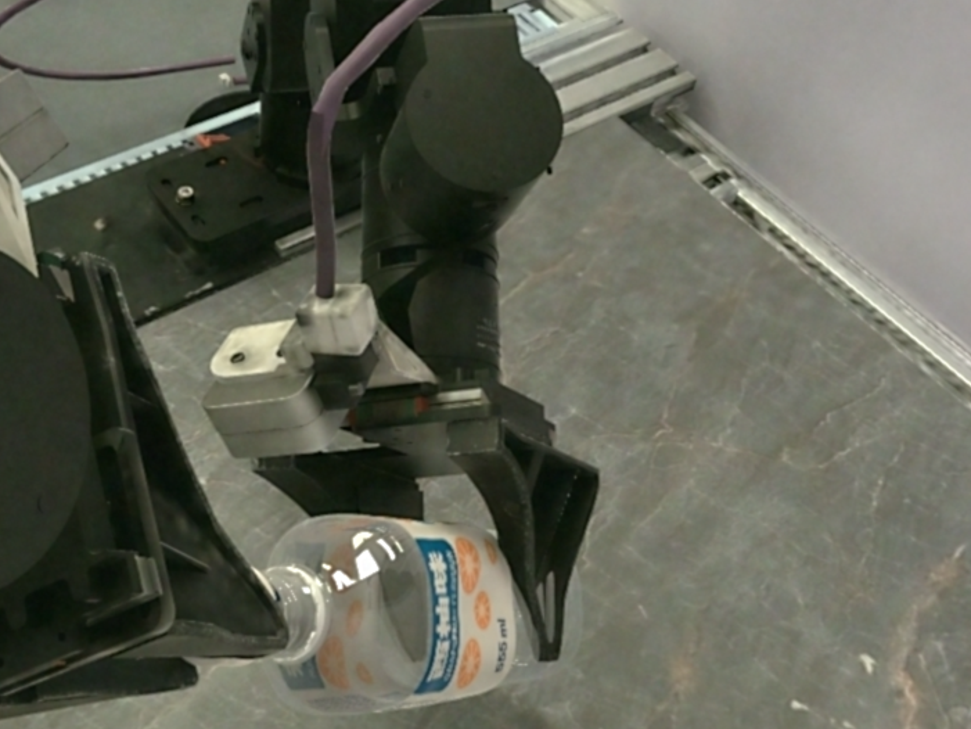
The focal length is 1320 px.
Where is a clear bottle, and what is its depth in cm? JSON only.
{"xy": [443, 589], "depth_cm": 45.5}
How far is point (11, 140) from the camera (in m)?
0.341
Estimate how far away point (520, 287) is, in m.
0.800
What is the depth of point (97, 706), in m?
0.602
